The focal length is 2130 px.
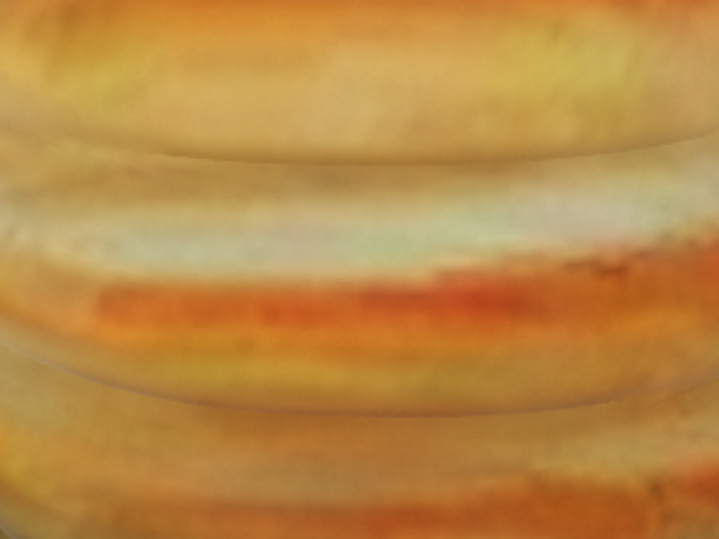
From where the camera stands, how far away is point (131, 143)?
0.119 m

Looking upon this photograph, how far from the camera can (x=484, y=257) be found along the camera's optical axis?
0.391 feet

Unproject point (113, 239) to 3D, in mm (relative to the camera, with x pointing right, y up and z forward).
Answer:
(-14, 2, 122)

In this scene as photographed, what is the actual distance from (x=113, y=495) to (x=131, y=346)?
12 millimetres

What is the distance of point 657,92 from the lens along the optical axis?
116 mm

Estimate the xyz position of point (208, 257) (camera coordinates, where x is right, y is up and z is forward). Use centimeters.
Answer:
(-0.8, 0.1, 12.0)

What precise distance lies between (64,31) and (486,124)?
2.3cm

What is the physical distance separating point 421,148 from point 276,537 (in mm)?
26

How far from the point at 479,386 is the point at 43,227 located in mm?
27

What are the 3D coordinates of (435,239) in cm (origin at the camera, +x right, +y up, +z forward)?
(0.4, 0.2, 11.9)

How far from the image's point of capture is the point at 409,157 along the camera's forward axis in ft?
0.385

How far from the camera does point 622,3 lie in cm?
11.0

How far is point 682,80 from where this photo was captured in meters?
0.116

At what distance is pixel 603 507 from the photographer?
0.422 ft

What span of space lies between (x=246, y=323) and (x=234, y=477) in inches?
0.49

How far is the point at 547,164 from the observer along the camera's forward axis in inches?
4.69

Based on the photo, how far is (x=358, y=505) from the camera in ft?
0.416

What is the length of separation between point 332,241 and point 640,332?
0.060ft
